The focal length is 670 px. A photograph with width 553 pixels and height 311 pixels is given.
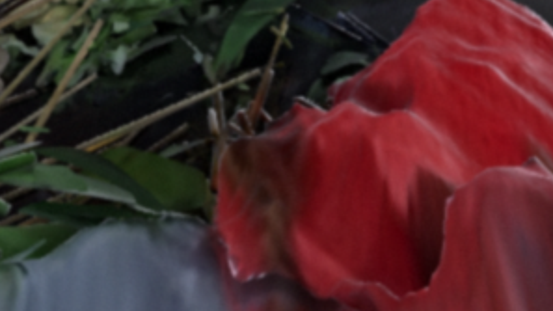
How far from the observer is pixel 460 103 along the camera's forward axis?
29.0 centimetres

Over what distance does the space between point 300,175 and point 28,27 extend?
0.819 feet

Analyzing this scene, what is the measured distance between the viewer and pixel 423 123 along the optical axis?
27.9 centimetres

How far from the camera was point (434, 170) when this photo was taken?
0.260 m

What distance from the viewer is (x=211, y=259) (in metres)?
0.277

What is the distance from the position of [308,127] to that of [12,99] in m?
0.187

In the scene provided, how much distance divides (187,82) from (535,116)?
20.9 cm

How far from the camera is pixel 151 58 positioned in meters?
0.423

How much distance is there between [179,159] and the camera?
0.366 meters

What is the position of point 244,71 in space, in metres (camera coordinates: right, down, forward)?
(-0.017, -0.049, 0.392)

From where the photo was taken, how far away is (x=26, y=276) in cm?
24.1

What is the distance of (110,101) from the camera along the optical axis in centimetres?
40.0

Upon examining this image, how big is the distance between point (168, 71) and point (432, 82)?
0.178m

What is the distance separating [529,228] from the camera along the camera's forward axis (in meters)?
0.211

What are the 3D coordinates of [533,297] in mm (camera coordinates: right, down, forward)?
(84, 46, 208)

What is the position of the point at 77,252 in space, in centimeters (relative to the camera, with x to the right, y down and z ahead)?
(-7.2, 3.6, 25.6)
